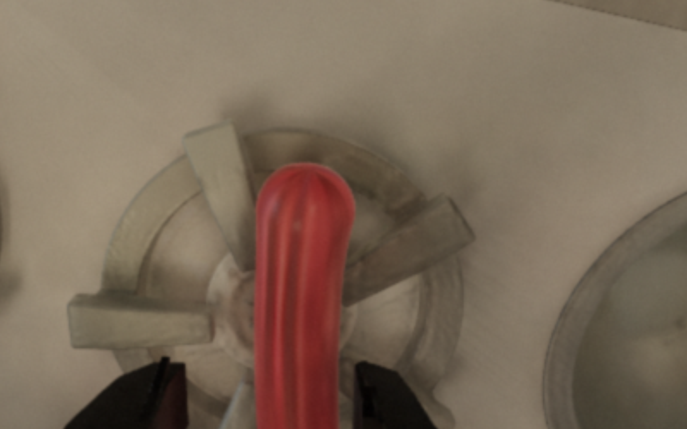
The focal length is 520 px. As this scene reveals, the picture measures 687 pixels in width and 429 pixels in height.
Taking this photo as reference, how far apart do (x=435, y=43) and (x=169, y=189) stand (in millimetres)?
100

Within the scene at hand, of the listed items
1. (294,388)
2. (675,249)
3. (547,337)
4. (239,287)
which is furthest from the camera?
(675,249)

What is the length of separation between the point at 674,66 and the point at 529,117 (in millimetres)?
48

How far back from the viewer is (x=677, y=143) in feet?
0.607

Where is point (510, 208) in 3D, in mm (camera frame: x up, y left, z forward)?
(3, -58, 189)

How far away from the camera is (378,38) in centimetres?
16.7

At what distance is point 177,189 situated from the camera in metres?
0.168

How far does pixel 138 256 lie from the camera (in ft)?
0.572

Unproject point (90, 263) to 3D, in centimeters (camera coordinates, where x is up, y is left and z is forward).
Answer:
(-1.8, 9.4, 18.5)

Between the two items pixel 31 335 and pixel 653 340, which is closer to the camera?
pixel 31 335

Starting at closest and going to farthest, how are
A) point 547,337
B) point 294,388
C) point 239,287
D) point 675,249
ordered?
point 294,388 < point 239,287 < point 547,337 < point 675,249

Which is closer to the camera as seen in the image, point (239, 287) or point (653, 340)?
point (239, 287)

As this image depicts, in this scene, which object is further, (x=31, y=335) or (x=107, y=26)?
(x=31, y=335)

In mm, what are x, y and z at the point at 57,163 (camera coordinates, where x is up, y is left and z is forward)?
(18, 100, 172)

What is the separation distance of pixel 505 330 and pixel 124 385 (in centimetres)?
13.9

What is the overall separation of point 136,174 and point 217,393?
0.302 feet

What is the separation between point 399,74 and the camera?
0.171 metres

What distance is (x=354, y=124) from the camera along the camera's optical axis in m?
0.175

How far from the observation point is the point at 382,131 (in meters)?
0.176

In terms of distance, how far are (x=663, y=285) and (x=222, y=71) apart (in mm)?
234

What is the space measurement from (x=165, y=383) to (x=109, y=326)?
0.172 ft

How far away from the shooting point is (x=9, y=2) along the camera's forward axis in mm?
154

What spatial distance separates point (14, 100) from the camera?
164 millimetres
